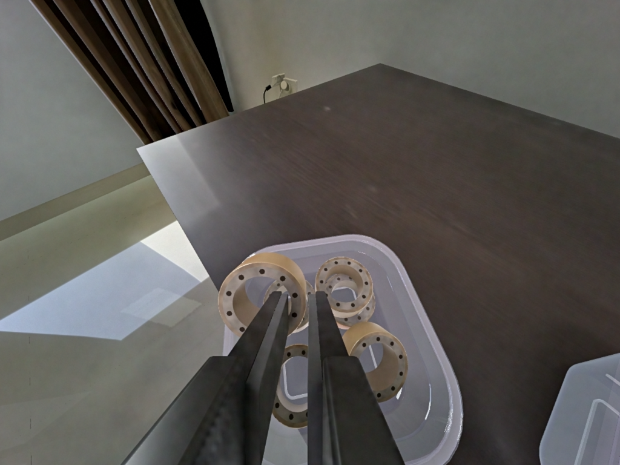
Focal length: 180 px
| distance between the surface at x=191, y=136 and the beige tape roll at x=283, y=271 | 33.6 cm |
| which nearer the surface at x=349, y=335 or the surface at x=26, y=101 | The surface at x=349, y=335 |
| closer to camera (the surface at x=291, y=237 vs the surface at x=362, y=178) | The surface at x=291, y=237 |
